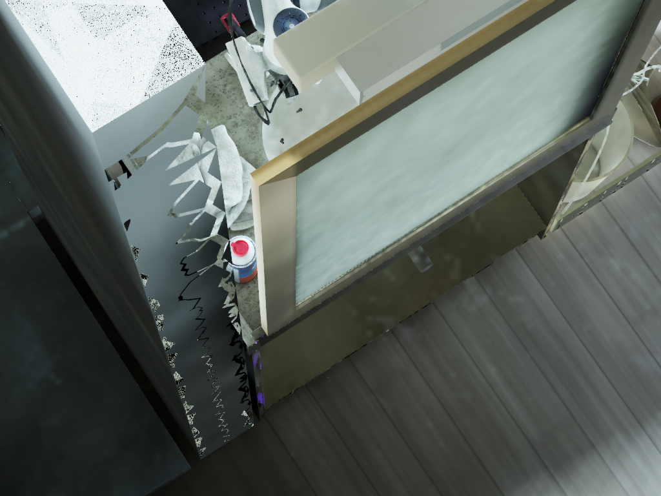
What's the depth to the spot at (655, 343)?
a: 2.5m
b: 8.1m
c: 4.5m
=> c
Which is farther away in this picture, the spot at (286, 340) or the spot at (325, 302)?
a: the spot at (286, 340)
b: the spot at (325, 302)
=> a
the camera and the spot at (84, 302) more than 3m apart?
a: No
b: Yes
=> b
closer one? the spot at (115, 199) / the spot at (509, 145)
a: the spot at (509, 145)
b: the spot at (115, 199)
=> b
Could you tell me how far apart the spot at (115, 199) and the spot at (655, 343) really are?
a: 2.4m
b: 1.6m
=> a
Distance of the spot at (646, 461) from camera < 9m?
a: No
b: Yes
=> b
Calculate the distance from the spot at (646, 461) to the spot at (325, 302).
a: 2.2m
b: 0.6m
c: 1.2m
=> c
